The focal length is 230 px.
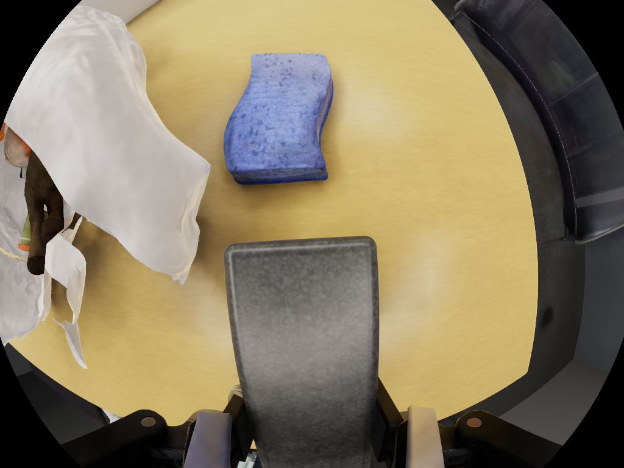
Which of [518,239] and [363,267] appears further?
[518,239]

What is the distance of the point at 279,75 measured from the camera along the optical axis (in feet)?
0.459

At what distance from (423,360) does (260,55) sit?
10.96 inches

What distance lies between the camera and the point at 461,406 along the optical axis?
14.2cm

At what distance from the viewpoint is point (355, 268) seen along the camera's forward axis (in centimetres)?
6.8

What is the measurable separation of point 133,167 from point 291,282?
0.078m

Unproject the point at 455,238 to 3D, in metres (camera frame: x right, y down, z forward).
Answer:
(0.113, 0.004, 0.153)

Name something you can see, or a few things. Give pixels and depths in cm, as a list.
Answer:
- dark grey eraser [292,318]: 6.5 cm
- blue sponge [266,127]: 13.5 cm

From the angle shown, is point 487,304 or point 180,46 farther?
point 180,46

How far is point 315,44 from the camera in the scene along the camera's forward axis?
0.166m

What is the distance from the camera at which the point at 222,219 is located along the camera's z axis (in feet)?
0.509

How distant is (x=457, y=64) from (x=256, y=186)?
0.258 meters

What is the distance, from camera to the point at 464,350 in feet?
0.481

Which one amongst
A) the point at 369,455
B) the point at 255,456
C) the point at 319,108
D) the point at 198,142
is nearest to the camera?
the point at 369,455

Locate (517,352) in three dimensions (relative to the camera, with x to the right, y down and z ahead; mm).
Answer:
(216, 125, 145)

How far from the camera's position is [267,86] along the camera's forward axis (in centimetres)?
13.9

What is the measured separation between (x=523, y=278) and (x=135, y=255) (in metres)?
0.297

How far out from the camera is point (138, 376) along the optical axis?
145mm
